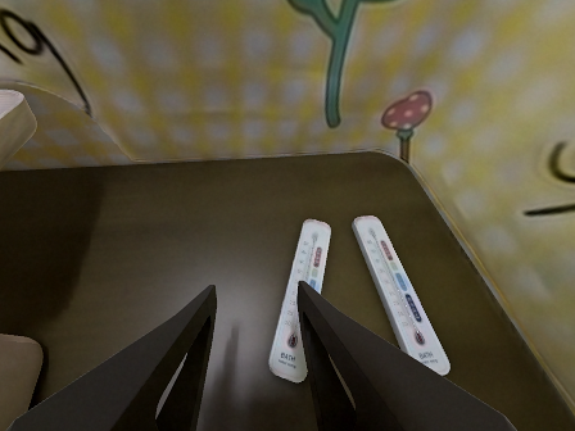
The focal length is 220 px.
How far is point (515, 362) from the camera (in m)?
0.176
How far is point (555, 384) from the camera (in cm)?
17.2
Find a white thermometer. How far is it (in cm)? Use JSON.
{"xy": [397, 299], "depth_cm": 19.0}
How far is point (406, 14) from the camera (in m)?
0.181
